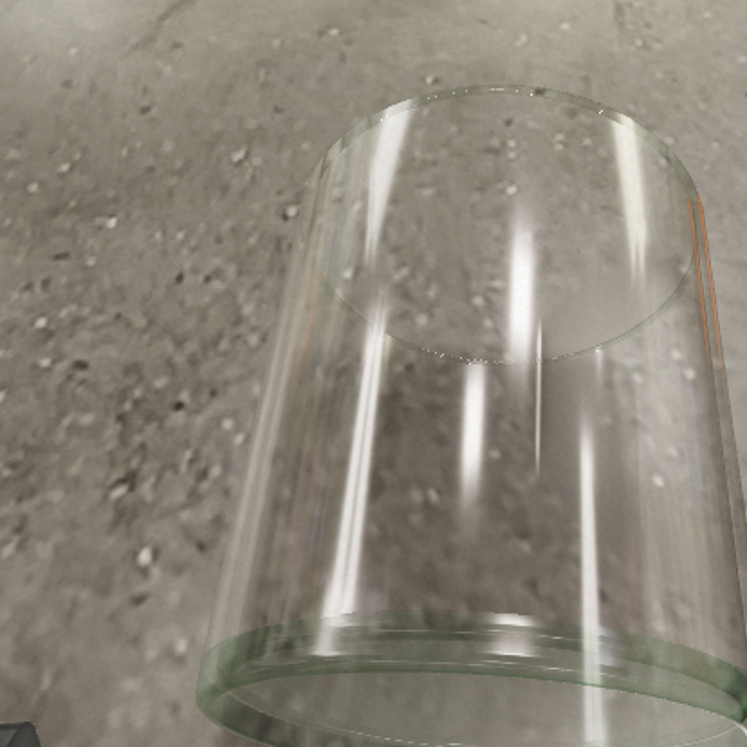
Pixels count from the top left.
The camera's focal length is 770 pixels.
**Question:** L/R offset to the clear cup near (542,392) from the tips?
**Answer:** Right 0.8 cm

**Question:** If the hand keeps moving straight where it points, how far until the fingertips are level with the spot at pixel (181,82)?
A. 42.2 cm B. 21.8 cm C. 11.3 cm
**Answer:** B. 21.8 cm

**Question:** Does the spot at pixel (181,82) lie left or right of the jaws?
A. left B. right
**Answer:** A. left

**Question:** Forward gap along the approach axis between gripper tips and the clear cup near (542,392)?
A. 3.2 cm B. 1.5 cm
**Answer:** B. 1.5 cm

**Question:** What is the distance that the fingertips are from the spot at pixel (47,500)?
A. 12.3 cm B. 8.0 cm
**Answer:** A. 12.3 cm

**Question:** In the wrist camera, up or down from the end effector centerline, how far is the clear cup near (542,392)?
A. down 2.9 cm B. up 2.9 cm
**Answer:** B. up 2.9 cm

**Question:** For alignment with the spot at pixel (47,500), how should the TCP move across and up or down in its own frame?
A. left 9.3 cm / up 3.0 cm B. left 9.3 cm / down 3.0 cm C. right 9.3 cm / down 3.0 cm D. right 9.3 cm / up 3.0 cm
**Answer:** B. left 9.3 cm / down 3.0 cm

